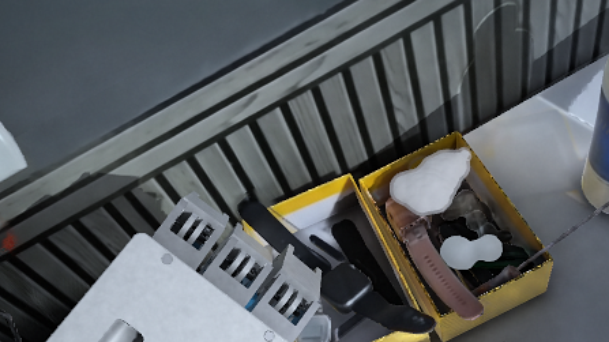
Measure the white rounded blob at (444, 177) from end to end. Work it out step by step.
Physical span ~ 6.7 cm
Edge pixels: (400, 204), (470, 163)
Apparent span = sqrt((470 - 400)**2 + (204 - 163)**2) = 81 px
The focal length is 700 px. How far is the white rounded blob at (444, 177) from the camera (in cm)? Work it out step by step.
Distance = focal length * physical span / apparent span = 700 * 6.7 / 81 = 57.9 cm
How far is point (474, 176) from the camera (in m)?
0.590
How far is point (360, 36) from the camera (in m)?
0.503
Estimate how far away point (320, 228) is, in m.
0.622
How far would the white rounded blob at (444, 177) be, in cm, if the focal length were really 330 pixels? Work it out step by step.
Distance = focal length * physical span / apparent span = 330 * 6.7 / 81 = 27.3 cm
